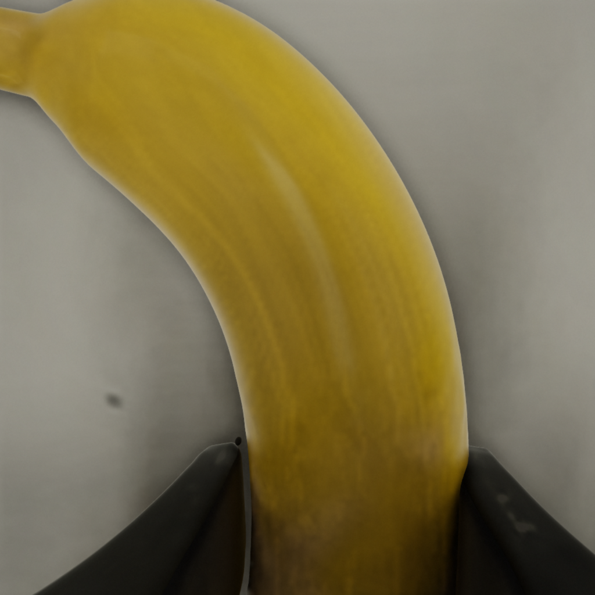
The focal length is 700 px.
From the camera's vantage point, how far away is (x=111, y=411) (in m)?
0.142

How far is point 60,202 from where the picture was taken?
135 millimetres

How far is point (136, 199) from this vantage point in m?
0.099

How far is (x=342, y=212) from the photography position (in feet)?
0.292

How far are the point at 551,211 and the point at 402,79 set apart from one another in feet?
0.119

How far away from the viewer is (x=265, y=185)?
0.089 metres

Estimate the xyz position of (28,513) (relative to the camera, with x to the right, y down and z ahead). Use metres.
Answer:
(-0.057, 0.045, 0.148)

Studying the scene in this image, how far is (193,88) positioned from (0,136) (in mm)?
62

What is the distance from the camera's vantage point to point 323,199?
89mm

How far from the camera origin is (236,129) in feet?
0.290

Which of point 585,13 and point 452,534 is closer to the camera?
point 452,534

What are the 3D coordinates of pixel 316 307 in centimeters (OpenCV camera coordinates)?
(0.2, 0.1, 9.0)

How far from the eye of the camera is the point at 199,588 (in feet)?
0.294

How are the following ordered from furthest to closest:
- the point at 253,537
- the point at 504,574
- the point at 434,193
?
the point at 434,193, the point at 253,537, the point at 504,574

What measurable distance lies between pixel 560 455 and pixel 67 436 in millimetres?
99

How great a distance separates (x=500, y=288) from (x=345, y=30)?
0.055m

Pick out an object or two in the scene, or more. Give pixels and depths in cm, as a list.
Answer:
- yellow banana (318, 390): 9.2 cm
